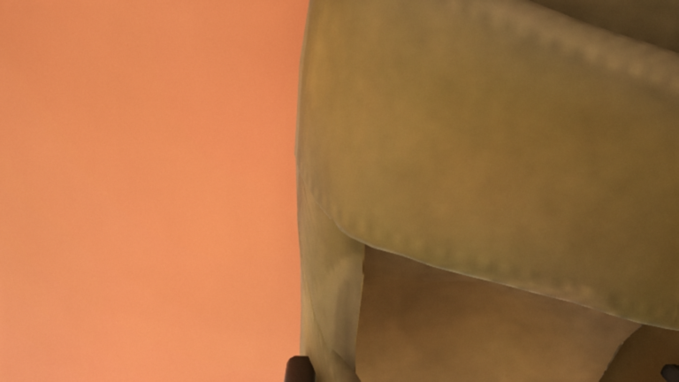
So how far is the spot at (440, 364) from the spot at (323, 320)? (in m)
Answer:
Somewhere around 0.063 meters.
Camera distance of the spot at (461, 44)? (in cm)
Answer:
Around 9.6 centimeters.
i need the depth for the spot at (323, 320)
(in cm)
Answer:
13.0 centimeters or so.
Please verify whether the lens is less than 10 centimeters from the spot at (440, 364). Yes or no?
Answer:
no
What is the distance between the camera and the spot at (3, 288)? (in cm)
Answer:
Roughly 25.5 centimeters from the viewpoint.
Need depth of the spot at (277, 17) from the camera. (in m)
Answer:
Close to 0.181 meters.
